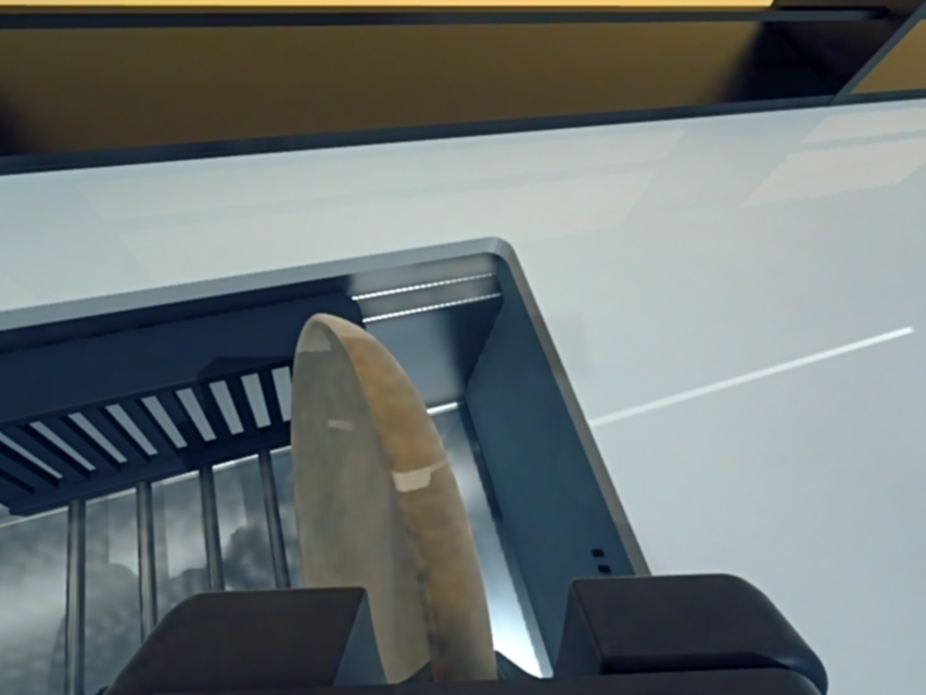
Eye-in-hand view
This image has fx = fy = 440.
- TCP to the black dish rack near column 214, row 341 along tool axis: 12.7 cm
- the black dish rack sideways correction: left: 13.2 cm
- vertical error from the tool axis to the black dish rack, wrist view: up: 7.1 cm
